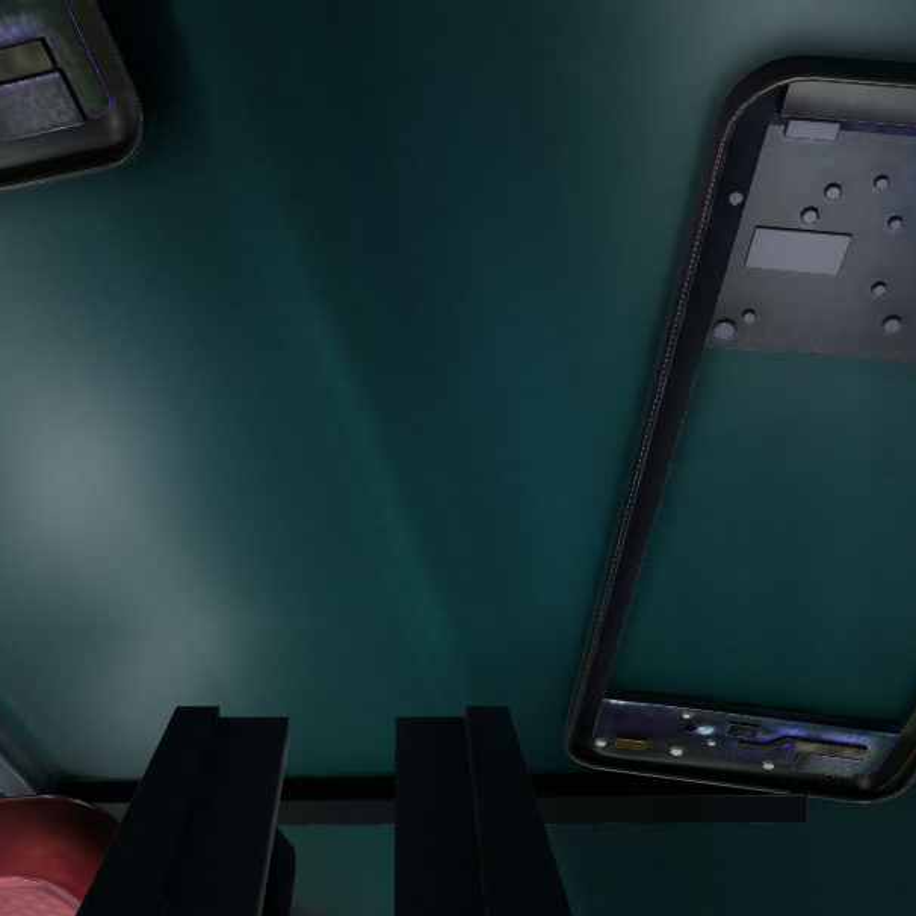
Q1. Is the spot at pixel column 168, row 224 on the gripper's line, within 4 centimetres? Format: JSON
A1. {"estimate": false}

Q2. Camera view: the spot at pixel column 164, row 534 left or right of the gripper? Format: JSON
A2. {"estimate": "left"}

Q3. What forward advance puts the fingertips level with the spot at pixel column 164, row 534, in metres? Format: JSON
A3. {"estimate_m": 0.111}

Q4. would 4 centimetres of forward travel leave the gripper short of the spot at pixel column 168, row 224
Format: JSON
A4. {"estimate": true}

